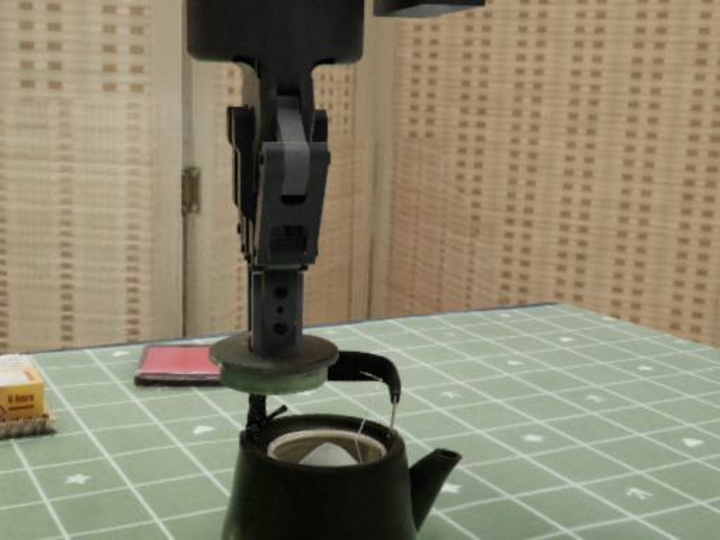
1. Is the brown spiral notebook at (44, 425) in front of the black kettle lid at (241, 373), as seen from the camera? Answer in JSON.
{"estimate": false}
2. Could you tell me how far apart the point at (667, 328) and the black kettle lid at (241, 373) really are in meters? No need to be exact. Answer in JSON.
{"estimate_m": 0.9}
3. How much farther than the point at (384, 386) is the point at (575, 16) from the camera in meters? No need to be exact. Answer in JSON.
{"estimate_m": 0.4}
